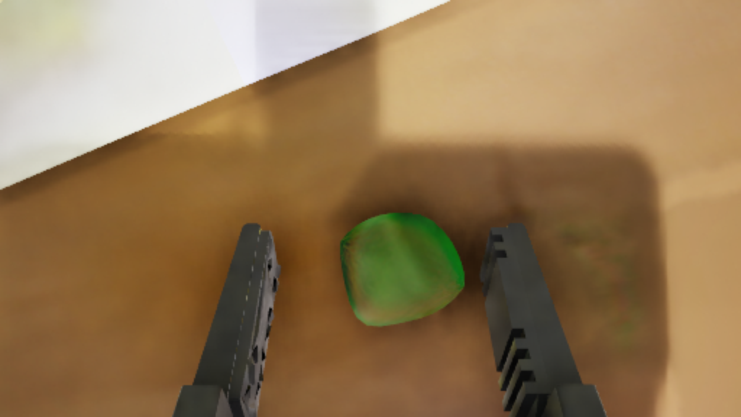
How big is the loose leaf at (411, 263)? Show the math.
Physical size: about 2.8 cm
Edge pixels: (344, 280), (457, 252)
Apparent size = sqrt((457 - 344)^2 + (280 - 252)^2) = 116 px
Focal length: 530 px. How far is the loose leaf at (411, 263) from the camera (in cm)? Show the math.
Depth = focal length * physical size / apparent size = 530 * 2.8 / 116 = 12.8 cm
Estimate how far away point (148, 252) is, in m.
0.132
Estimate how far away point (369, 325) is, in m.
0.128
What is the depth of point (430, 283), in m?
0.124
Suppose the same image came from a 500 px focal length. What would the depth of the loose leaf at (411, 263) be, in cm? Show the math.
Depth = focal length * physical size / apparent size = 500 * 2.8 / 116 = 12.1 cm
